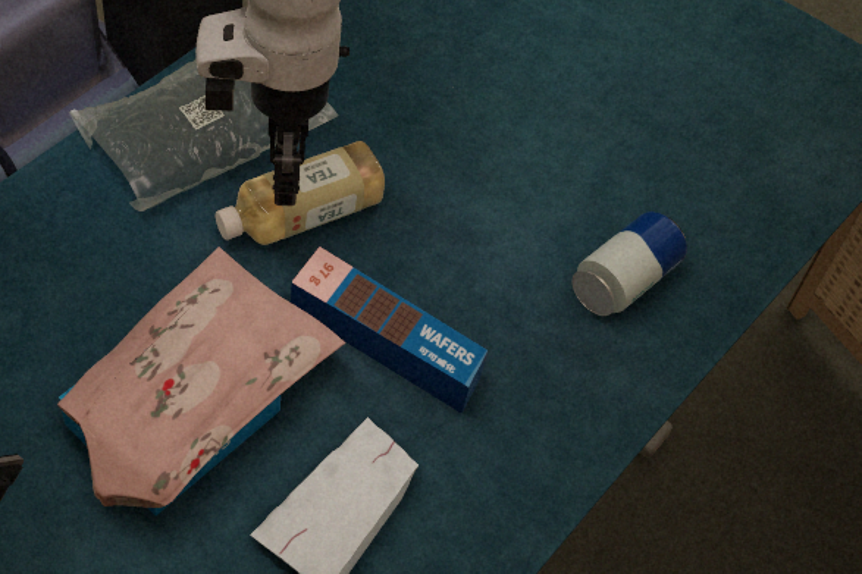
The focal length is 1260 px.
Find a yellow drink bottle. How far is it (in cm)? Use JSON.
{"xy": [323, 201], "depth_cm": 134.6}
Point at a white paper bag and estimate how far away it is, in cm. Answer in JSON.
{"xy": [345, 496], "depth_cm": 116.7}
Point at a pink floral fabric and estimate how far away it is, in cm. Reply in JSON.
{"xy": [132, 420], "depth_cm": 113.8}
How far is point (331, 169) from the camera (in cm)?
135.8
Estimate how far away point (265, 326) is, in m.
1.222
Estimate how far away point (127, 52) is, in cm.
179.2
